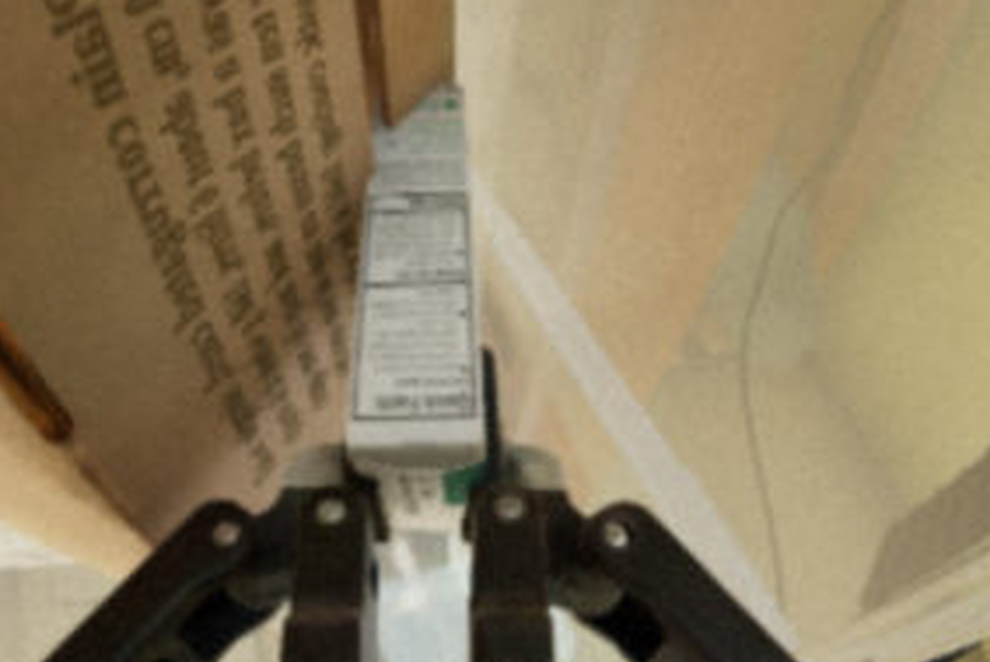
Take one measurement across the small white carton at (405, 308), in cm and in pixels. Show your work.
Actual size ≈ 2.3 cm
Opposite edges: (357, 308), (478, 308)
Apparent size = 478 - 357 = 121 px
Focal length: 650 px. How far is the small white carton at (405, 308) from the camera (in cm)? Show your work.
Depth = focal length * actual size / apparent size = 650 * 2.3 / 121 = 12.4 cm
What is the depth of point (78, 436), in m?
0.090
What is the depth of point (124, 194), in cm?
8.5
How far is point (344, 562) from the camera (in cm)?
9.5
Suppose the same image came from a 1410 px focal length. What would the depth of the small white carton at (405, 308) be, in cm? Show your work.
Depth = focal length * actual size / apparent size = 1410 * 2.3 / 121 = 26.8 cm
